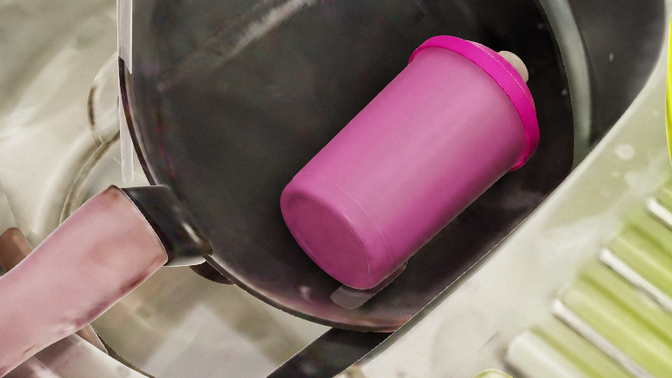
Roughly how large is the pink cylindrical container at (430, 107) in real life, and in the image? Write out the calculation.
Actual span ≈ 12.3 cm
Opposite edges: (313, 261), (495, 82)
Span in the image = √((495 − 313)² + (261 − 82)²) = 255 px
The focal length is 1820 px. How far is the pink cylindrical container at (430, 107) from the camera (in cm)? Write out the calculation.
Distance = focal length × actual span / span in the image = 1820 × 12.3 / 255 = 87.8 cm
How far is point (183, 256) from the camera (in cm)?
81.5
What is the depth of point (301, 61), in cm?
91.8
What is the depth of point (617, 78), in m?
0.956
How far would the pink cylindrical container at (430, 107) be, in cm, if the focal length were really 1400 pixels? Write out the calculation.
Distance = focal length × actual span / span in the image = 1400 × 12.3 / 255 = 67.5 cm
